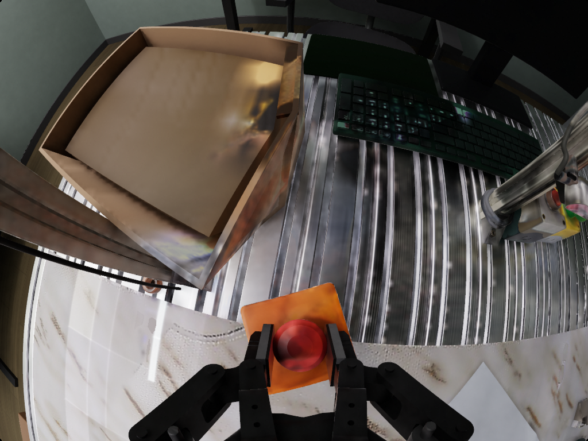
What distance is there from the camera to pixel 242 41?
0.201 meters

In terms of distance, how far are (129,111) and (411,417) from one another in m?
0.303

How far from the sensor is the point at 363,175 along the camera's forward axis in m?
0.322

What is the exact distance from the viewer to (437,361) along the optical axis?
23.1cm

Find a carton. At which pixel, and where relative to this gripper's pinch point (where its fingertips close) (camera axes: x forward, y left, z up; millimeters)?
(236, 129), offset (31, 47, 144)

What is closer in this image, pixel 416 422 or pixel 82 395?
pixel 416 422

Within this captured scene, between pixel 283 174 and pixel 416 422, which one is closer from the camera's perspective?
pixel 416 422

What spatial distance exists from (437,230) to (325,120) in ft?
0.703

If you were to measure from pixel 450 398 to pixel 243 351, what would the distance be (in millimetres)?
260

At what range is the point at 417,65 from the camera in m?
0.392

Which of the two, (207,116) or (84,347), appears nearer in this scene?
(207,116)

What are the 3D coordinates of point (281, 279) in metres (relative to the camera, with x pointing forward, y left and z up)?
(0.279, 0.015, -0.067)

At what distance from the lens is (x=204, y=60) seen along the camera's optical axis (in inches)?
8.29

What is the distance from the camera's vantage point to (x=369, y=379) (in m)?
0.101

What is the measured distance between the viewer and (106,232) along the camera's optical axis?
0.129 meters

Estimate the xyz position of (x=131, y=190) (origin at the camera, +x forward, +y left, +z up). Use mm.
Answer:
(161, 122, 23)

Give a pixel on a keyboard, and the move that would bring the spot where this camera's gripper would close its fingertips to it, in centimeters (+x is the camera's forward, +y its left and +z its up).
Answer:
[503, 158], offset (15.5, -33.6, 17.7)

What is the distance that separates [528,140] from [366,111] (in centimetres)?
35.3

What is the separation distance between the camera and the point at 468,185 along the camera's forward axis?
0.307 metres
